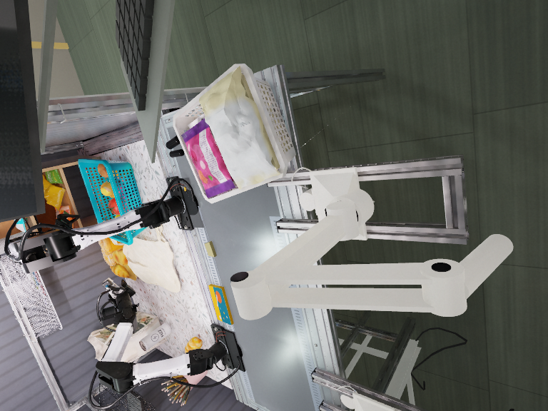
In this image, the depth of the computer keyboard at (135, 29) is roughly 1.4 ft.
In this image, the depth of pixel (112, 222) is roughly 3.2 ft.
In this image, the depth of the cream bag at (155, 270) is roughly 4.5 ft.
In this image, the depth of the white wire basket at (20, 290) is roughly 4.2 ft.
In this image, the depth of pixel (68, 357) is roughly 5.1 ft.
